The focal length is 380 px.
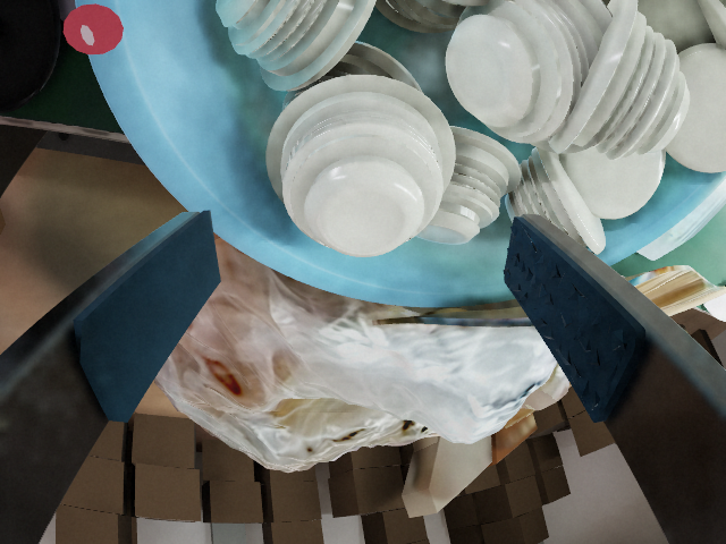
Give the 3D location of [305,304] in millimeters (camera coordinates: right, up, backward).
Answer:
(-49, -27, -317)

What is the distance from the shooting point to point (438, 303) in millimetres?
232

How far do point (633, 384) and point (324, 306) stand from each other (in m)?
0.281

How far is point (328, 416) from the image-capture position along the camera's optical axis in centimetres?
64.6

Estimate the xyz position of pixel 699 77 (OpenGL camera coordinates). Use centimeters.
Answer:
(18.2, 10.5, -12.6)

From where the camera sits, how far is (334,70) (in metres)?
0.160

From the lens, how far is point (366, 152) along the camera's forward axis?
129 mm

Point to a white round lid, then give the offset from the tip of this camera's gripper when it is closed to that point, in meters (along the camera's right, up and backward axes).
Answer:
[349,187], offset (-0.004, 0.022, -0.033)

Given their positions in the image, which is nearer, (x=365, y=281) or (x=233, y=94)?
(x=233, y=94)

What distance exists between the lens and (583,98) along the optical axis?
0.351 ft

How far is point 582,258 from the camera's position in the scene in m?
0.063

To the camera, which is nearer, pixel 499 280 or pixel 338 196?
pixel 338 196

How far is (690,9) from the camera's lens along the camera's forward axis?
108 mm

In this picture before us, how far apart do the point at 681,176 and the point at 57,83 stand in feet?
1.481

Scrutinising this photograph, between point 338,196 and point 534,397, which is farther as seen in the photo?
point 534,397

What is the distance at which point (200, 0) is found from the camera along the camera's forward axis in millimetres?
130

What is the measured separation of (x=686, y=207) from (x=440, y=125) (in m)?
0.198

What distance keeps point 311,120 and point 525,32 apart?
0.088 metres
